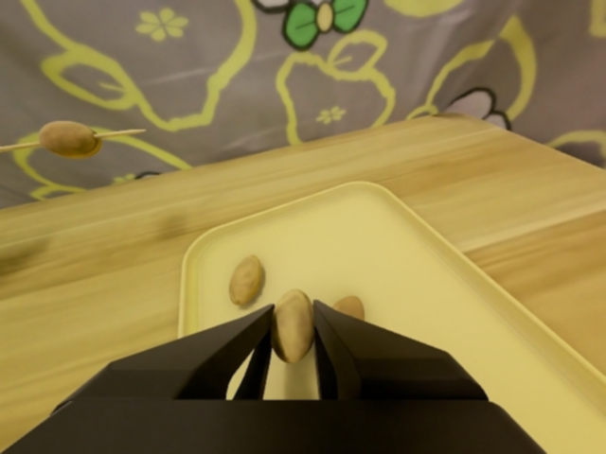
depth to the point at <305, 379>:
11.6 centimeters
the point at <85, 333> depth (from camera):
15.0 centimeters
which farther the point at <517, 322> or the point at <522, 250>:
The point at <522, 250>
